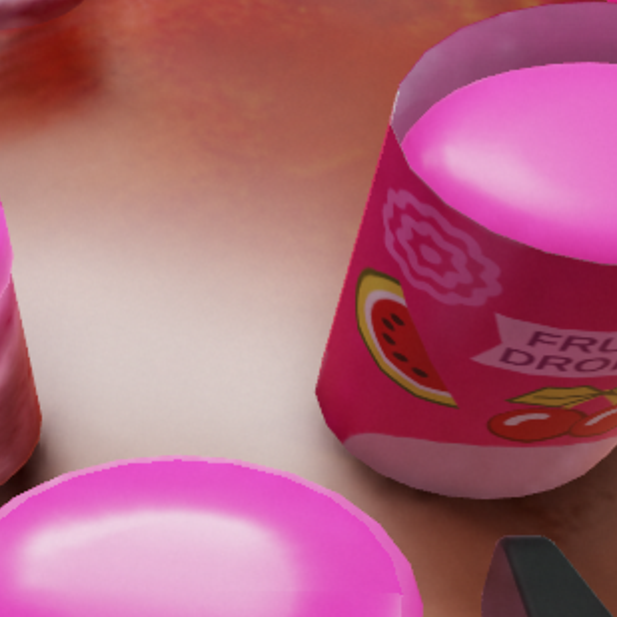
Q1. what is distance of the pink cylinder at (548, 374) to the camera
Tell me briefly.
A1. I'd estimate 12.8 centimetres.

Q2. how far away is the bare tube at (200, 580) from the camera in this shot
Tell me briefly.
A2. The camera is 9.4 centimetres from the bare tube at (200, 580).

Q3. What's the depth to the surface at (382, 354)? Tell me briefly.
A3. Maybe 13.8 centimetres.

